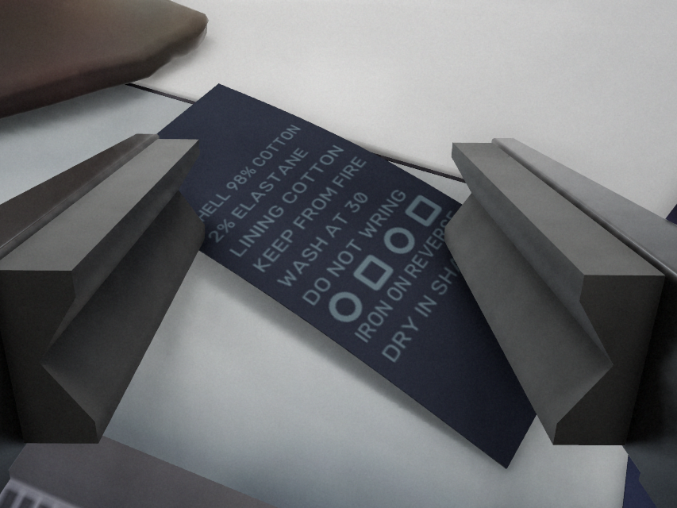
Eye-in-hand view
Measure how far the spot at pixel (366, 186) and the spot at pixel (318, 144) are from each other. Give it in mm. Answer: approximately 15 mm
Measure how far the spot at pixel (130, 363) and the spot at pixel (120, 158) are from each other. Give it in mm. Answer: approximately 35 mm
Measure how far the spot at pixel (61, 239) and the spot at pixel (360, 188) are from each other. Give it in mm. Answer: approximately 71 mm
distance camera the spot at pixel (360, 188)
Give it in mm. Answer: approximately 124 mm
How much further from the lens than the spot at pixel (120, 158) is the spot at pixel (175, 25), in mm? Answer: approximately 58 mm
What distance is the spot at pixel (366, 186) from the camera at, in mm? Answer: approximately 124 mm
Check whether the distance from the camera to the spot at pixel (318, 144) is below 50 mm. Write 1 for yes and 0 for no. Answer: 0
What distance is the spot at pixel (61, 239) from the camera at, in mm? Answer: approximately 62 mm
